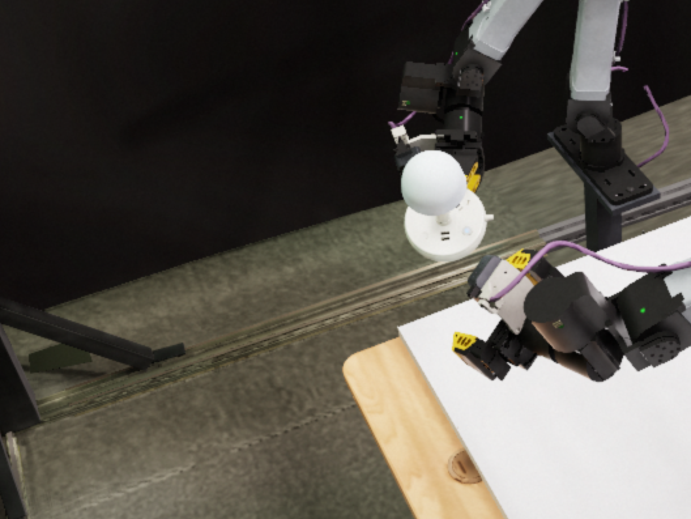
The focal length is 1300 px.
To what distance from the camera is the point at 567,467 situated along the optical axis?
1.65 meters

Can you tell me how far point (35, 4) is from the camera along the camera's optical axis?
7.809 feet

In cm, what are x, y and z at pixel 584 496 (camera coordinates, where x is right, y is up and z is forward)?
(29.0, -28.7, 161.7)

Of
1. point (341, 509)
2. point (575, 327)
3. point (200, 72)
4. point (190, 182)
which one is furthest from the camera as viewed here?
point (190, 182)

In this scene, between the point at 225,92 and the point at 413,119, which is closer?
the point at 225,92

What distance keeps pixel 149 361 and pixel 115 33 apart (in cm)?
65.9

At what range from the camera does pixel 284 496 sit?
2.41m

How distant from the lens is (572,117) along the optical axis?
194.5 cm

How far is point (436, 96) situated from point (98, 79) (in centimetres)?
84.4

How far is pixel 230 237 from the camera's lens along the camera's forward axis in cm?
288.1

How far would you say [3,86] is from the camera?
8.086ft

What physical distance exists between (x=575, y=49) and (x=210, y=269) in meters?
1.22

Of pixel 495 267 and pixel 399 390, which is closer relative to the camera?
pixel 495 267

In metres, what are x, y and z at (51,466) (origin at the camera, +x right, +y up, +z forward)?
(-0.577, -0.405, 2.543)

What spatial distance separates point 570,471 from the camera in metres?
1.65

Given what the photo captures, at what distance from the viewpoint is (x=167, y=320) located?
9.127 feet

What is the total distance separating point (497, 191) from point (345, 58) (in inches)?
19.96
